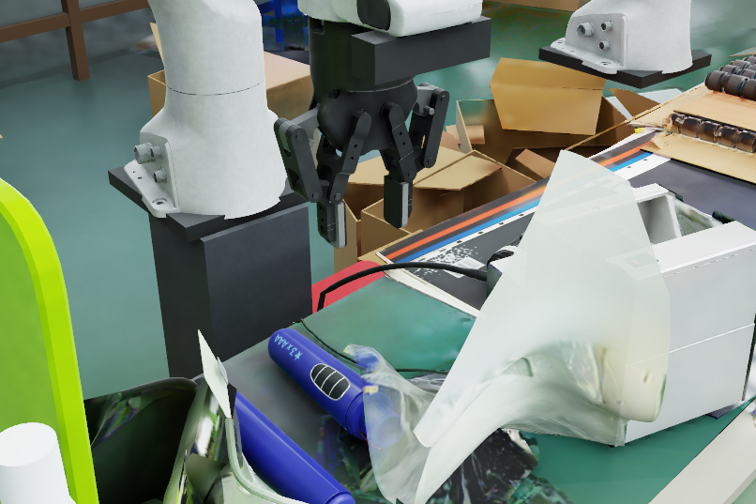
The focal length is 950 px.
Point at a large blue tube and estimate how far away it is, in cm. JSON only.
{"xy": [309, 372], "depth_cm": 75.2}
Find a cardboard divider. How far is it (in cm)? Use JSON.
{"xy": [724, 114], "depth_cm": 121.5}
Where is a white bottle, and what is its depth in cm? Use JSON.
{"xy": [13, 464], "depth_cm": 33.2}
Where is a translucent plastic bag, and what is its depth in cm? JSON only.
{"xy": [584, 287], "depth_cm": 53.7}
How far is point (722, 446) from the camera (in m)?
0.709
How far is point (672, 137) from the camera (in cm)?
122.8
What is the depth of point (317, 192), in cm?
66.1
